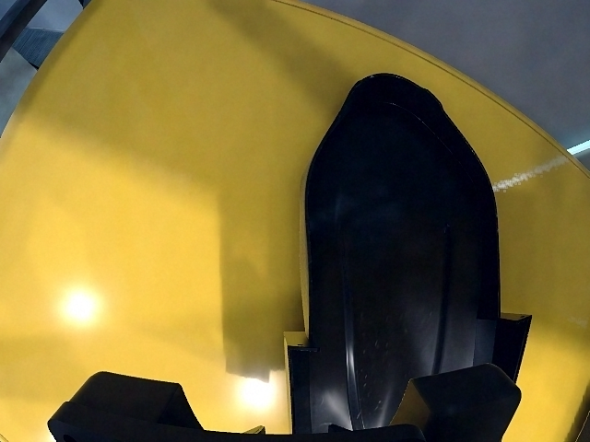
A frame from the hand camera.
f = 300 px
Question: Is the spot at pixel (x=49, y=99) at a distance of less than 60cm from the tips of the gripper fingers? Write 1 for yes and 0 for no.
Answer: 1

Question: the spot at pixel (x=71, y=295) less than 30cm from the end effector fingertips
Write 1 for yes and 0 for no.
Answer: 1

Question: Need the left-right offset of the spot at pixel (x=75, y=366) wrt the fingertips.
Answer: left by 16.0cm

Question: What distance separates the spot at pixel (x=75, y=366) from the camera?
Answer: approximately 16.1cm

